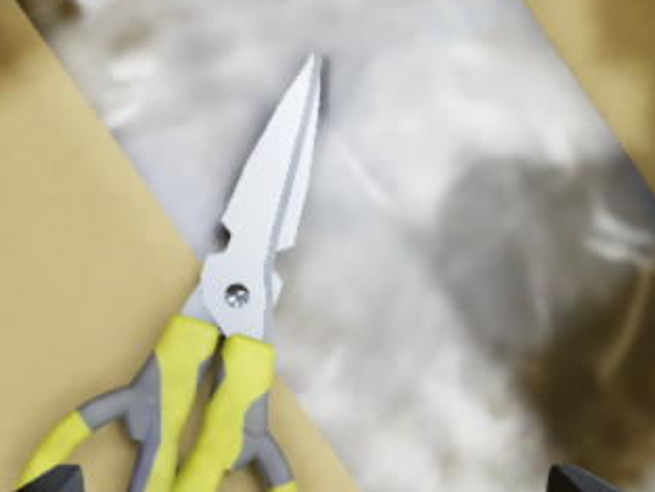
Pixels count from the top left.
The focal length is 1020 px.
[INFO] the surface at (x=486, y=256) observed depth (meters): 0.35
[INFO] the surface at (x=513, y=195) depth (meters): 0.35
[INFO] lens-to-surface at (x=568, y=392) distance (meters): 0.35
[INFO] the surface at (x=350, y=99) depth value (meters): 0.35
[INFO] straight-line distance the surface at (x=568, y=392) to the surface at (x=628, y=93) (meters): 0.10
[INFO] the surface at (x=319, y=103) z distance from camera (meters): 0.35
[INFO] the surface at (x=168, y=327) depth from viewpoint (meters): 0.31
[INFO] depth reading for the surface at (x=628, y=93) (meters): 0.34
